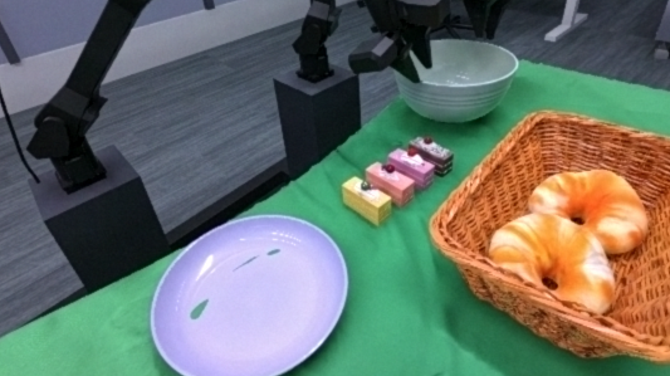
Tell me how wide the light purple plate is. 8 inches
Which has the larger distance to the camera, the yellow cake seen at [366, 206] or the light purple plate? the yellow cake
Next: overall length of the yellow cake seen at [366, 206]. 3 inches
